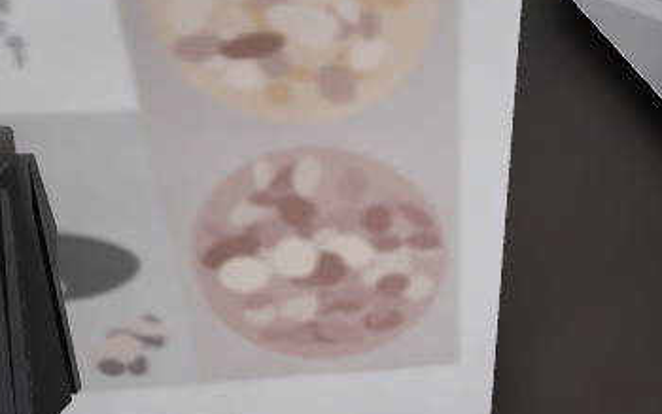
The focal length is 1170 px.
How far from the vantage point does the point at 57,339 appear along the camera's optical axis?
0.085m

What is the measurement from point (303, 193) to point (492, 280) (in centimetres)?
3.6

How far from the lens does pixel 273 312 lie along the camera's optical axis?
19.3 cm

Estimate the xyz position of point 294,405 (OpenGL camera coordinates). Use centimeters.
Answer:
(-0.6, -3.5, -21.0)

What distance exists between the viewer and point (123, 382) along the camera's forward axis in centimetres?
20.4

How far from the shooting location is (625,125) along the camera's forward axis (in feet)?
0.925

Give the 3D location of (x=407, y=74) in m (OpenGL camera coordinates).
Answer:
(0.011, 0.018, -0.160)

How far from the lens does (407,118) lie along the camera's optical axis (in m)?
0.165

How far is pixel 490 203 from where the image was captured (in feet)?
0.581

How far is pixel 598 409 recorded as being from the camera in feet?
0.737

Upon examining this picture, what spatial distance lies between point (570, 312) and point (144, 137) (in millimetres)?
111

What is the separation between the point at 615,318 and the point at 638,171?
0.046 m

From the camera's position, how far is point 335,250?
18.4cm

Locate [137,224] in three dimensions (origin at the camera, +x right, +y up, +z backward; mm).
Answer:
(-29, -3, -180)

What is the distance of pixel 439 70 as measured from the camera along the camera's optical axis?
0.523 ft

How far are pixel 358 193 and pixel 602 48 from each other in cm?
15.1
